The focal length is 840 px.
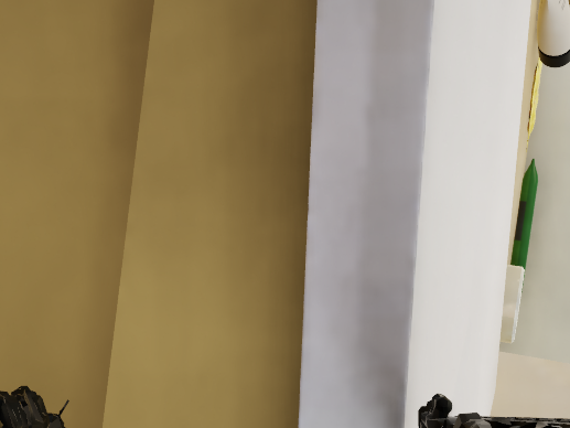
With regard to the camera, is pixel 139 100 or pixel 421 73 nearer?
pixel 421 73

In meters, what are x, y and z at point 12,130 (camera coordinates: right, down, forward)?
(-0.061, -0.019, 0.191)

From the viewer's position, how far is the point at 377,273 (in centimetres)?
10.6

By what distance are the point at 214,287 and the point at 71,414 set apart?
0.059 meters

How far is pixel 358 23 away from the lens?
10.2 centimetres

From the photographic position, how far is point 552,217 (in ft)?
2.791

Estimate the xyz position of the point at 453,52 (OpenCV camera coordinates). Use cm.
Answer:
(2.4, -2.3, 12.0)

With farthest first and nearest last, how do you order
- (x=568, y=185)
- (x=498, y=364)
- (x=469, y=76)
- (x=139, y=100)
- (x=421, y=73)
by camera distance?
(x=568, y=185) > (x=498, y=364) > (x=139, y=100) > (x=469, y=76) > (x=421, y=73)

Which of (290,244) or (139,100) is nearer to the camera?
(290,244)

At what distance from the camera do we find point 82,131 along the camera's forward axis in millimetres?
186

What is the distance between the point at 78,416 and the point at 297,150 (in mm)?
83

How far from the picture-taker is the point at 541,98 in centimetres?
85.5

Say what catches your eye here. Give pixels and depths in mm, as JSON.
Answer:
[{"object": "white tube", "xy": [551, 1], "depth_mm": 557}, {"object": "green stick", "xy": [517, 246], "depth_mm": 804}]

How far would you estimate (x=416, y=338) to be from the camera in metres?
0.111

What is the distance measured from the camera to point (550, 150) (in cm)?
85.2

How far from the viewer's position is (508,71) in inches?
9.82

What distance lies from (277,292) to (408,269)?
4.7 centimetres

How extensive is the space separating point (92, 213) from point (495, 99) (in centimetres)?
10.1
